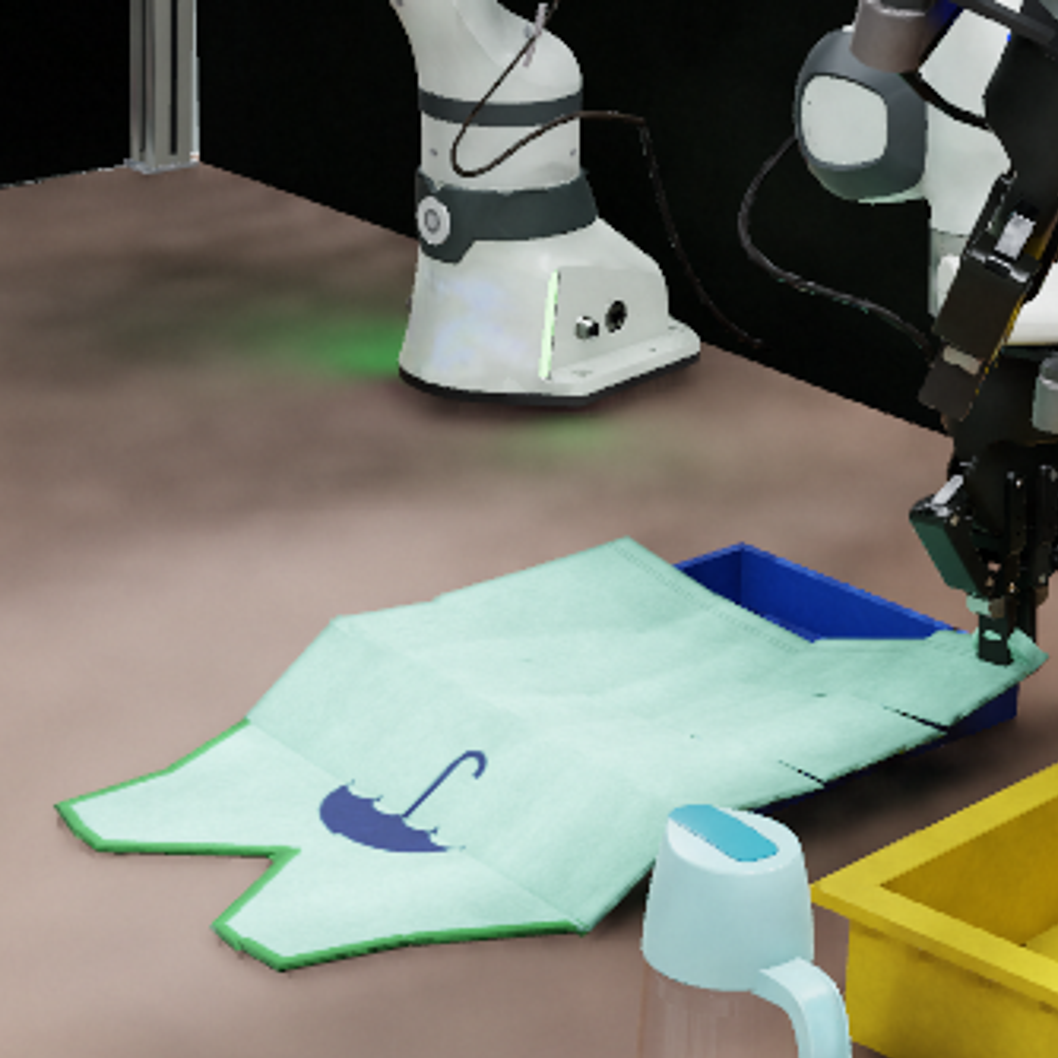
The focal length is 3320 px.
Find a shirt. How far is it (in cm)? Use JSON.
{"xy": [559, 752], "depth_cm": 172.2}
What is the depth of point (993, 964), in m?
1.45
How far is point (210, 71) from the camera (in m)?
2.90
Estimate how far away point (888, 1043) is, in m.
1.53
